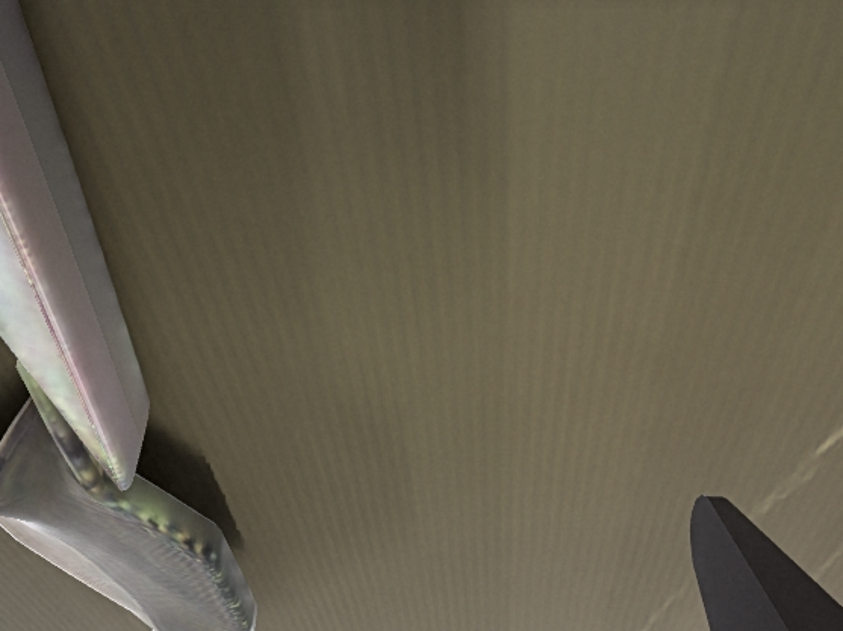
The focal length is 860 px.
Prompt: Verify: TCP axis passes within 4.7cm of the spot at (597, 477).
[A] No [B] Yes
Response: [A] No

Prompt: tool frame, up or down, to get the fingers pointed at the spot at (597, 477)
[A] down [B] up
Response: [A] down

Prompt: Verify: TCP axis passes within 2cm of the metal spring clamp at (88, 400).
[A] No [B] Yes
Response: [A] No

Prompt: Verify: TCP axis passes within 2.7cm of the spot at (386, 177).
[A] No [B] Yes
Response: [B] Yes

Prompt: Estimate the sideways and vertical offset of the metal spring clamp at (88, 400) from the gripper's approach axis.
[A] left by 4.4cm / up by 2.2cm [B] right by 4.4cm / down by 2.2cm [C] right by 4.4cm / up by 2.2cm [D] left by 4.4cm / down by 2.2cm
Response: [D] left by 4.4cm / down by 2.2cm

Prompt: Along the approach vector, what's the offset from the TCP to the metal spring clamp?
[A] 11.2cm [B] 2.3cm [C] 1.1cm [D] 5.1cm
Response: [D] 5.1cm

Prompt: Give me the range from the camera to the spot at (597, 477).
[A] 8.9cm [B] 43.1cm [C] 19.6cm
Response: [C] 19.6cm

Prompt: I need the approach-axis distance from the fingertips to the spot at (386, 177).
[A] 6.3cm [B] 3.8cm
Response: [A] 6.3cm

